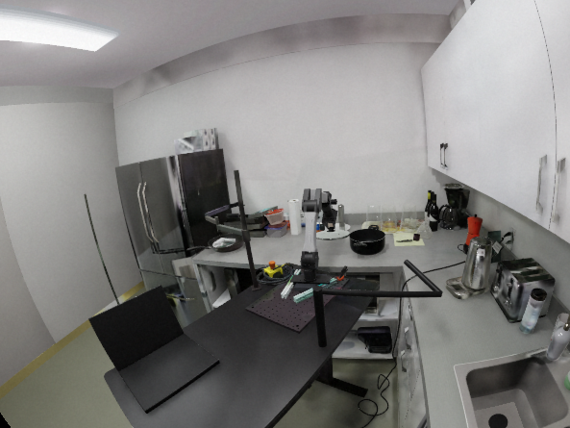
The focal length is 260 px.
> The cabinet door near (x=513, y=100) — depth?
It's 20.5 in away.
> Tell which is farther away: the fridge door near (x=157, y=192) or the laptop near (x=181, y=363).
The fridge door, it's more distant.
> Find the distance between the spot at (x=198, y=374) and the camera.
Looks like 29.3 in.
